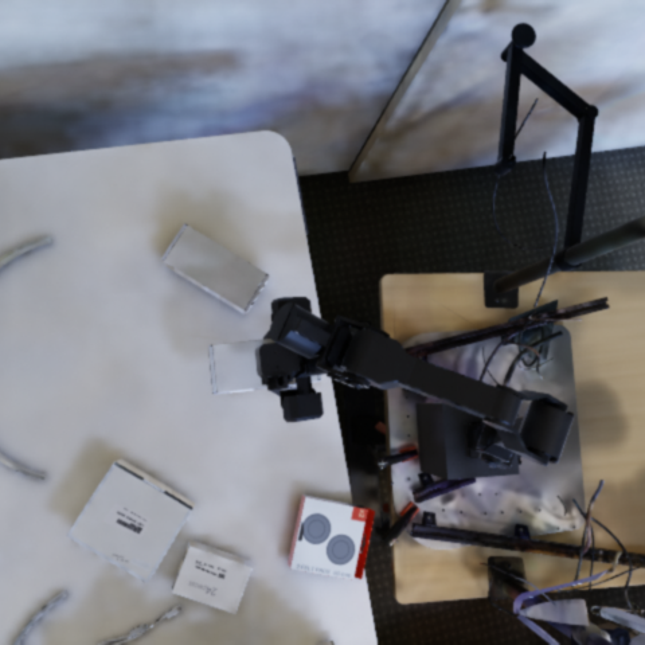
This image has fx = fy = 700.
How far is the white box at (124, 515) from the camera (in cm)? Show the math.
Physical span: about 14.8 cm
Opposite edges: (91, 495), (171, 544)
Apparent span = sqrt((171 - 91)^2 + (544 - 495)^2) = 94 px
Depth = focal length * physical span / apparent span = 700 * 14.8 / 94 = 110.2 cm
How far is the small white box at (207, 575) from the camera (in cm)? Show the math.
Physical span: about 11.2 cm
Opposite edges: (180, 565), (244, 588)
Apparent span = sqrt((244 - 180)^2 + (588 - 565)^2) = 68 px
Depth = focal length * physical span / apparent span = 700 * 11.2 / 68 = 115.3 cm
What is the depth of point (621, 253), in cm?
241.8
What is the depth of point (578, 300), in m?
1.564
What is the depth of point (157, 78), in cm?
142.9
